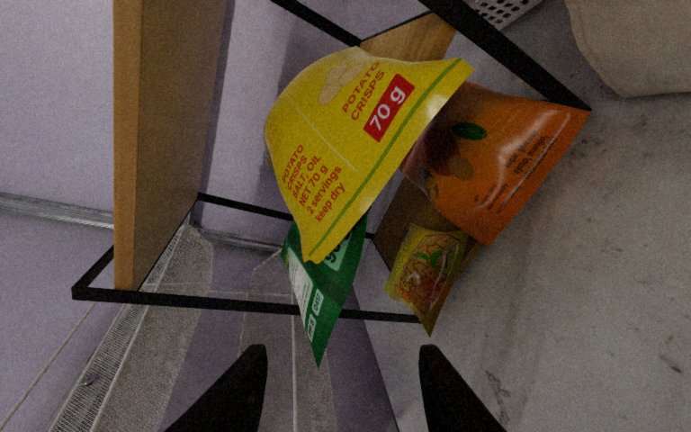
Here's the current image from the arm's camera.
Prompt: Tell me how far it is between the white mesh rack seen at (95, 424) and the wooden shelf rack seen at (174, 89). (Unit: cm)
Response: Somewhere around 25.1 centimetres.

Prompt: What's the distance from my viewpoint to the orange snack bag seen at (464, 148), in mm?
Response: Somewhere near 236 millimetres.

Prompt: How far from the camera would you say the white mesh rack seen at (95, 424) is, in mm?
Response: About 169 millimetres.

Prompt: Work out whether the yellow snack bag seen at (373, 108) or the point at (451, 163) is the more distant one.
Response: The point at (451, 163), I'd say.

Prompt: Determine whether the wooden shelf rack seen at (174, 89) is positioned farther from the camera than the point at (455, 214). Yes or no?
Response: No

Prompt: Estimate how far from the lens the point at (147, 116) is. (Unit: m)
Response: 0.150 metres from the camera.

